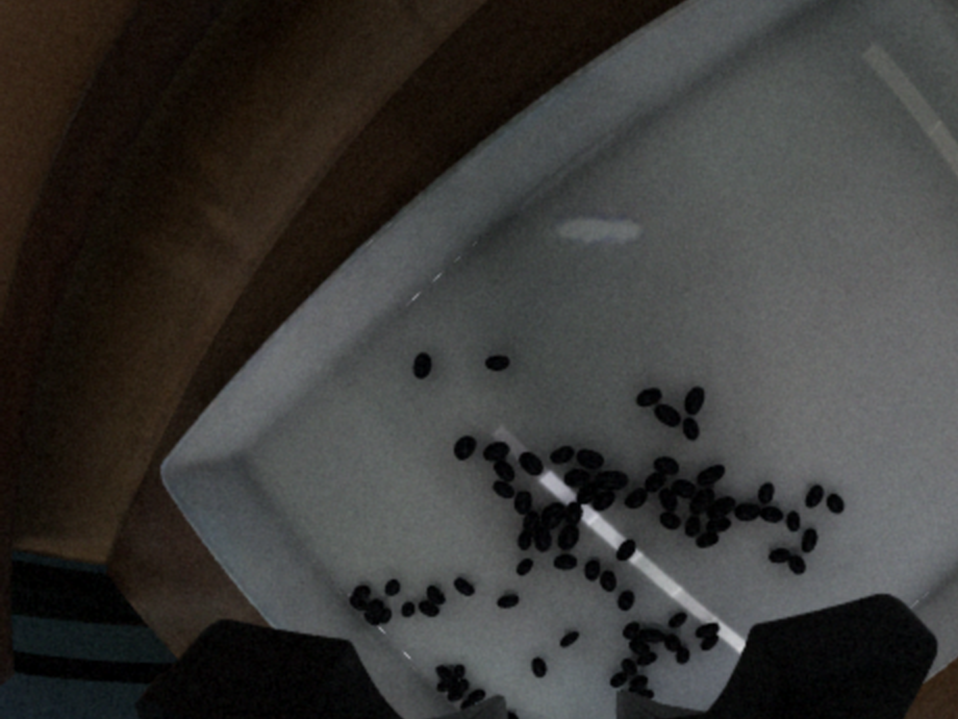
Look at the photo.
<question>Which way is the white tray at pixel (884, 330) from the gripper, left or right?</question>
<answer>Right</answer>
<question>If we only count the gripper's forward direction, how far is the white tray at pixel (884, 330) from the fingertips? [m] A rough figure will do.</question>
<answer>0.04 meters</answer>
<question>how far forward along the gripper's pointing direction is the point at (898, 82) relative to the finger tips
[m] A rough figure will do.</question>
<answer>0.04 meters</answer>
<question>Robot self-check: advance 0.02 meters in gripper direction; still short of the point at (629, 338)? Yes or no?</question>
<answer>Yes</answer>
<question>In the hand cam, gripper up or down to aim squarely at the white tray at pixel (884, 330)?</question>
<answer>Up</answer>
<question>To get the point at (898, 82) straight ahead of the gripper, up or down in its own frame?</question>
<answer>Up</answer>
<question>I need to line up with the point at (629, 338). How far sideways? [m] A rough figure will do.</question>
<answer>Right by 0.02 meters</answer>
